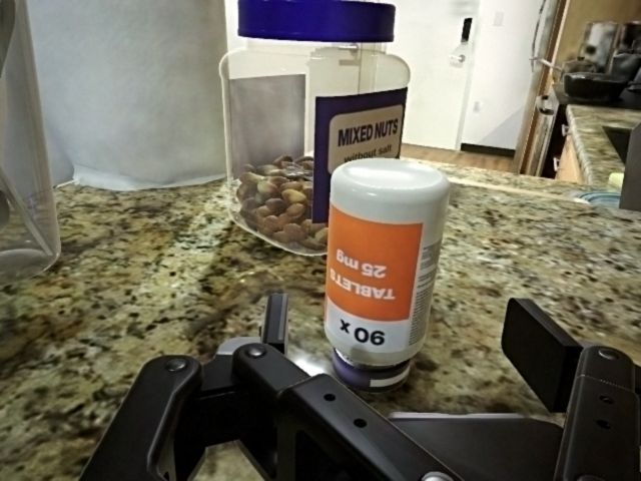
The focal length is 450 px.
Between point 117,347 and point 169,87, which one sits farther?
point 169,87

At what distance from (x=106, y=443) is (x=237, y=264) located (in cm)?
24.8

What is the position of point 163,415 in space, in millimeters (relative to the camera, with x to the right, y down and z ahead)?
(-32, 35, 90)

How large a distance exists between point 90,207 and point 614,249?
0.458 meters

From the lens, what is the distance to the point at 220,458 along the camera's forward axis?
18.4 cm

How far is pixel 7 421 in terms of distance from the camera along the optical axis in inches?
7.74

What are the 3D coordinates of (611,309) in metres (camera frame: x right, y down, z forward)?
(0.190, 0.045, 0.292)

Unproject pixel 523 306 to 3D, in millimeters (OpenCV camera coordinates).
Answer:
(68, 22, 150)

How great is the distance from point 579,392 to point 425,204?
8.9cm

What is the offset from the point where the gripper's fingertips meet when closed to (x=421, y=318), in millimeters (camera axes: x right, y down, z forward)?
(17, 9, 27)

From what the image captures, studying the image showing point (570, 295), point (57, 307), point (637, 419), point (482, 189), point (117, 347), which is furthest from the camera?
point (482, 189)

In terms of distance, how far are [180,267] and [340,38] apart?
7.41 inches

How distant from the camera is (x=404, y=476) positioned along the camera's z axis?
72mm

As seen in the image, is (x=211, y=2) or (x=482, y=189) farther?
(x=482, y=189)

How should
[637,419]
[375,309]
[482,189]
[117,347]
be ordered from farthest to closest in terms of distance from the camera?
[482,189] > [117,347] > [375,309] > [637,419]

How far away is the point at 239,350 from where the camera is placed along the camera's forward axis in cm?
11.4

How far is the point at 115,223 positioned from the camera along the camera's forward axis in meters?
0.383

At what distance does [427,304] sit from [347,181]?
0.219ft

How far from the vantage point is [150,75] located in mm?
416

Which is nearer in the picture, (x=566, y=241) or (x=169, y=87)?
(x=566, y=241)

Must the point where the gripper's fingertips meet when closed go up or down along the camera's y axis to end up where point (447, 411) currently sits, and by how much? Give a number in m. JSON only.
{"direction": "down", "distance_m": 0.054}

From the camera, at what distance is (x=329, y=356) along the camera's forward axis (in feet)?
0.794

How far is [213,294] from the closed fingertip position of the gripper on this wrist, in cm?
15.4

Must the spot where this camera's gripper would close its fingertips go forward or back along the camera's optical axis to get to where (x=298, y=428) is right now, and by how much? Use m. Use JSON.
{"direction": "back", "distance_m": 0.082}

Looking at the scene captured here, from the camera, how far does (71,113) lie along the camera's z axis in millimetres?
432

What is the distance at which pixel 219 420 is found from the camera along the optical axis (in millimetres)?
109

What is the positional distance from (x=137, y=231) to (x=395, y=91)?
0.233m
